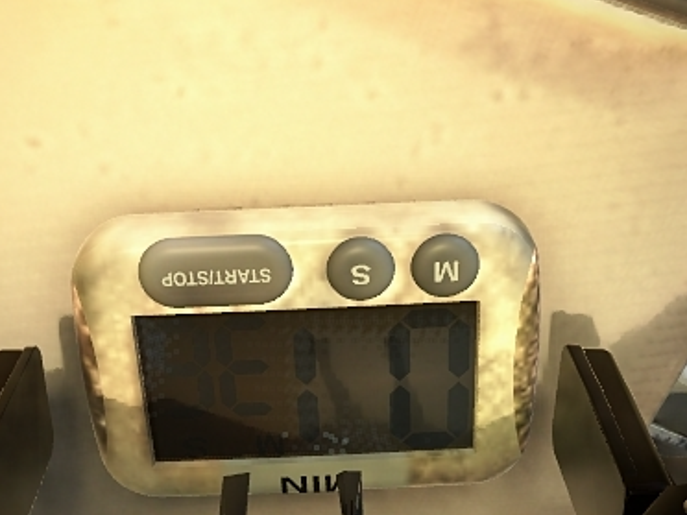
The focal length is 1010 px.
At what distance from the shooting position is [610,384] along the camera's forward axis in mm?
154

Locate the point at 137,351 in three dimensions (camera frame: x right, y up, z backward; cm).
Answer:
(-3.8, -1.7, -18.6)

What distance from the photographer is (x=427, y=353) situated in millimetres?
188

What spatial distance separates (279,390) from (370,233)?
0.121ft

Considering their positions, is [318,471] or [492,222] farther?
[318,471]

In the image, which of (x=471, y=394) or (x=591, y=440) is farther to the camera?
(x=471, y=394)

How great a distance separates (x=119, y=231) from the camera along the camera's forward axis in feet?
0.582

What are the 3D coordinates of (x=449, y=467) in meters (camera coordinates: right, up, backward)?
(0.021, -0.041, -0.199)

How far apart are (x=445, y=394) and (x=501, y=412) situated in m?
0.011

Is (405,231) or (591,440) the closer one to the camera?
(591,440)

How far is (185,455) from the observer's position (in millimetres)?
197

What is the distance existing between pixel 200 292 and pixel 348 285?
2.6cm

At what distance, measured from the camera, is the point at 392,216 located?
0.178 metres

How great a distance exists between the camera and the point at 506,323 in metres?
0.184

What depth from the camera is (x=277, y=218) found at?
179 mm

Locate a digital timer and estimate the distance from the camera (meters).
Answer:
(377, 298), 0.181 meters

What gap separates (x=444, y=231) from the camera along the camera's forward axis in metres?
0.176
